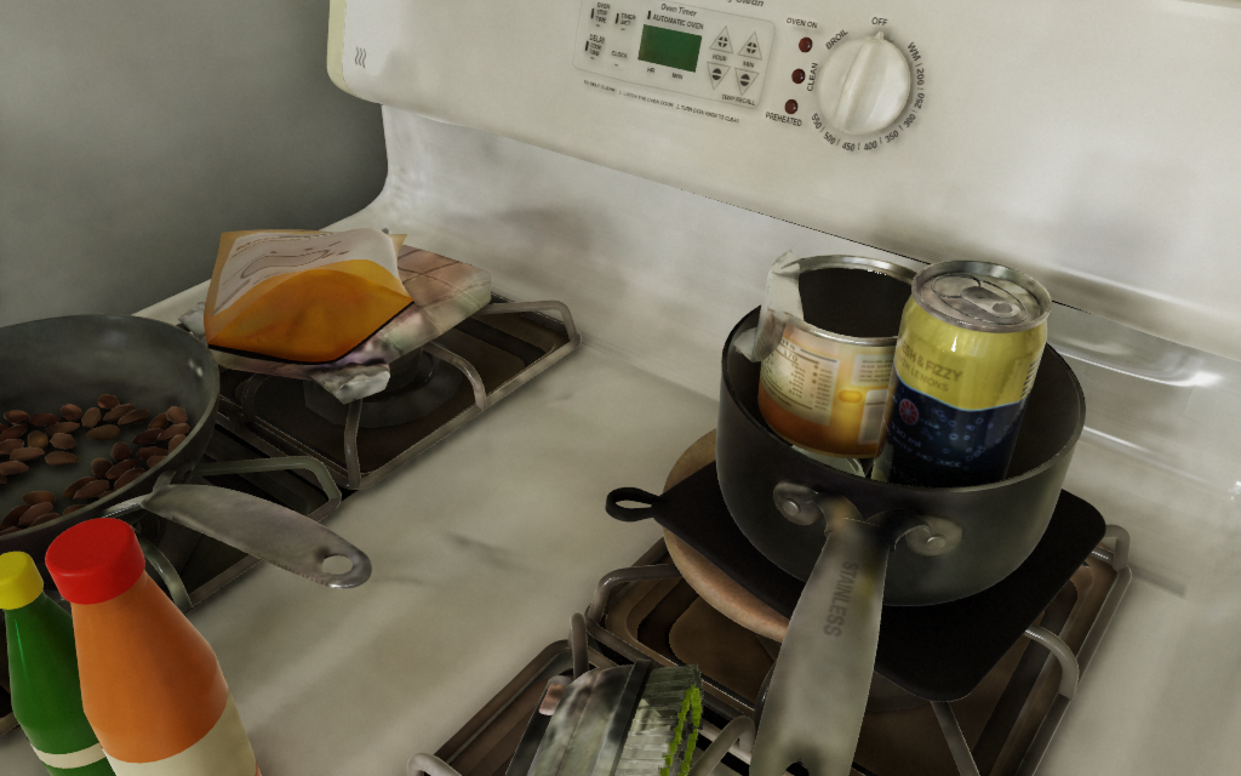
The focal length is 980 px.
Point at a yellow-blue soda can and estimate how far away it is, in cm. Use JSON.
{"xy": [987, 317], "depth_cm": 37.8}
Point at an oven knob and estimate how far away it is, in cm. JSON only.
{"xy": [865, 74], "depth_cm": 53.5}
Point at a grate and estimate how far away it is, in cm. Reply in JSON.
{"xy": [524, 377], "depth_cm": 68.4}
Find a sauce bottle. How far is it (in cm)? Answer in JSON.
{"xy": [183, 718], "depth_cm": 36.2}
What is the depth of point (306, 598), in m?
0.530
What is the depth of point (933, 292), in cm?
39.3
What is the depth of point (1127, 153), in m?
0.489
